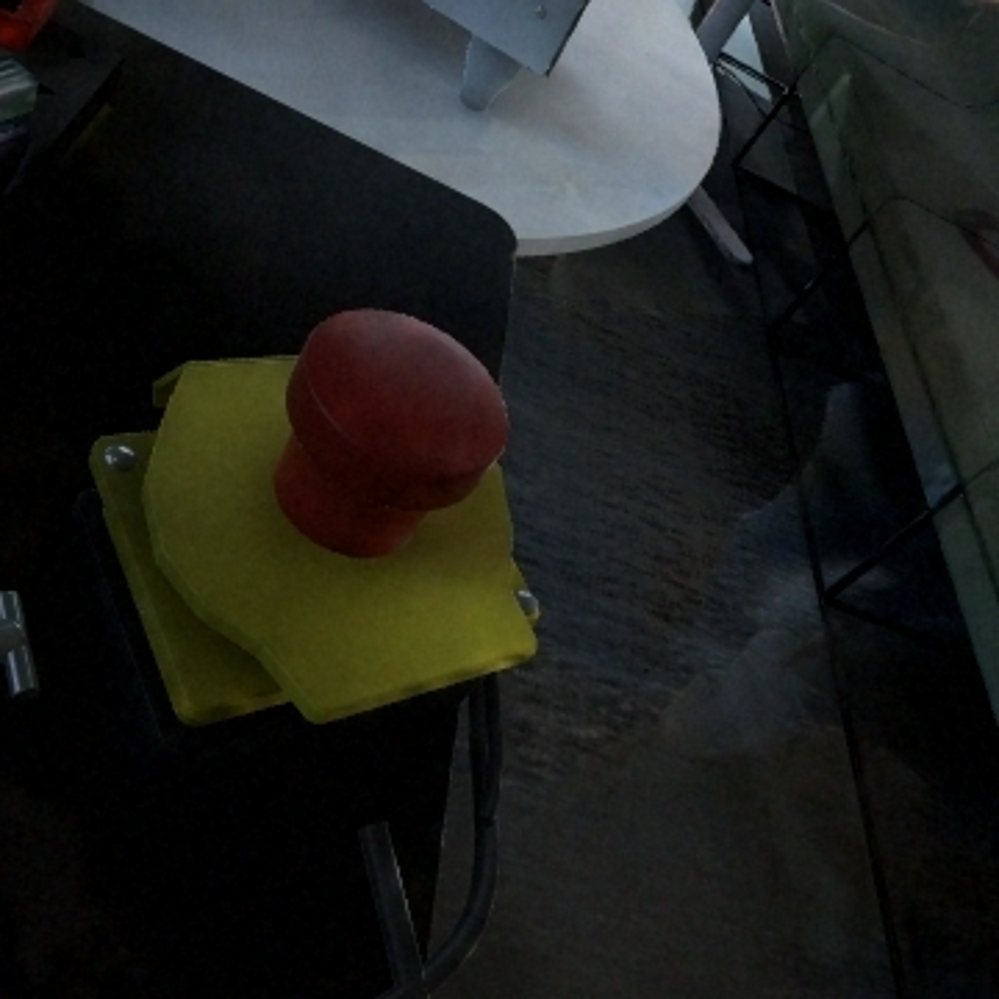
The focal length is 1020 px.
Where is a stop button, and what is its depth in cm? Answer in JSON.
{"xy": [281, 553], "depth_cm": 18.3}
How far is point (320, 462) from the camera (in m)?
0.169
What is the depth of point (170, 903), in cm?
19.2
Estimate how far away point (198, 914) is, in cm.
19.3
